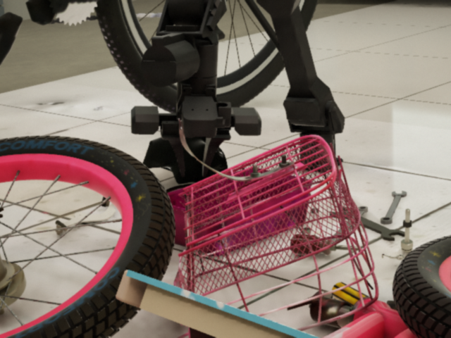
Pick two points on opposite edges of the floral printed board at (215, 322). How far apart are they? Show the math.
True span ≈ 2.2 cm
Edges: (211, 335), (222, 302)
Apparent span = √((222 − 211)² + (335 − 302)²) = 35 px
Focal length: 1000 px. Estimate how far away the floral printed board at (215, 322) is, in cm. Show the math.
Distance from the camera = focal length × true span / apparent span = 1000 × 2.2 / 35 = 62.9 cm
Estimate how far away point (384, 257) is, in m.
1.362
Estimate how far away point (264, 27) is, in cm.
207.1
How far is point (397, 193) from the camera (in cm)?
161.0
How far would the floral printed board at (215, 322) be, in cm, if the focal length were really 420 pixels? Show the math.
Distance from the camera = focal length × true span / apparent span = 420 × 2.2 / 35 = 26.4 cm
